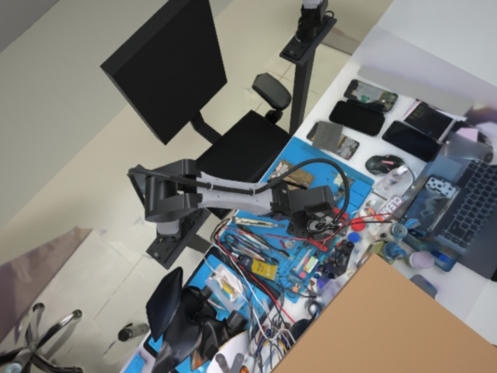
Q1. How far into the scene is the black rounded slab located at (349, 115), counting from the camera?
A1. 37.5 inches.

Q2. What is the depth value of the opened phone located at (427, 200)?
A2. 32.7 inches.

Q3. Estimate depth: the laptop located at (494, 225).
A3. 31.4 inches.

